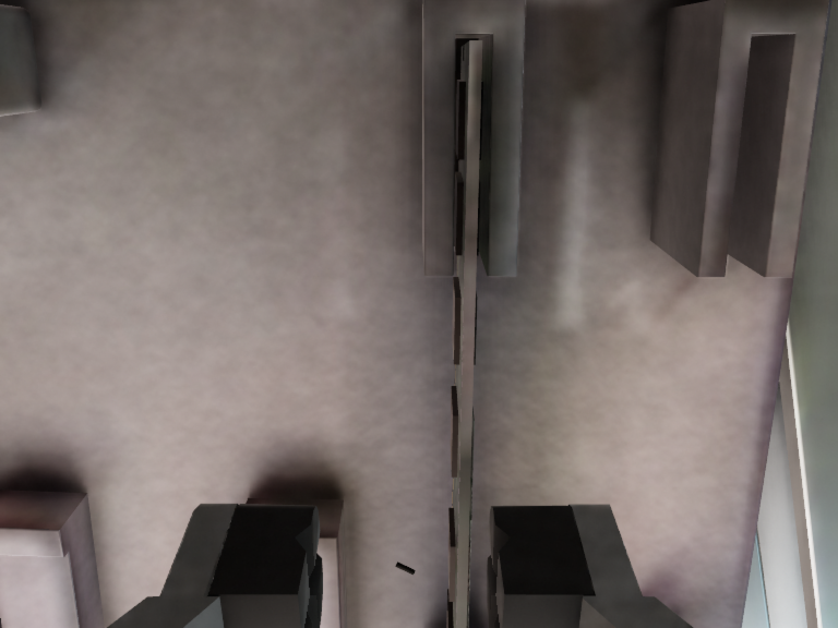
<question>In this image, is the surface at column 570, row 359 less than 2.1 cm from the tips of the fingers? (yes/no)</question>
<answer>No.</answer>
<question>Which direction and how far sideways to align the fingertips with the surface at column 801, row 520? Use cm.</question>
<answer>Right 7.5 cm.</answer>
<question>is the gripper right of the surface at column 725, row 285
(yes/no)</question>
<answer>No.</answer>
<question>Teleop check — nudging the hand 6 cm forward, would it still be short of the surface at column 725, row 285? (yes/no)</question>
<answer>No.</answer>
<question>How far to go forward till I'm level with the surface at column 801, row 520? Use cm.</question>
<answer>4.0 cm.</answer>
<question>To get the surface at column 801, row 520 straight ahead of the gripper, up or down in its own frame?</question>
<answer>Down.</answer>
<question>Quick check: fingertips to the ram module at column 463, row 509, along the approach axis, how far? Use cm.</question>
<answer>0.6 cm.</answer>
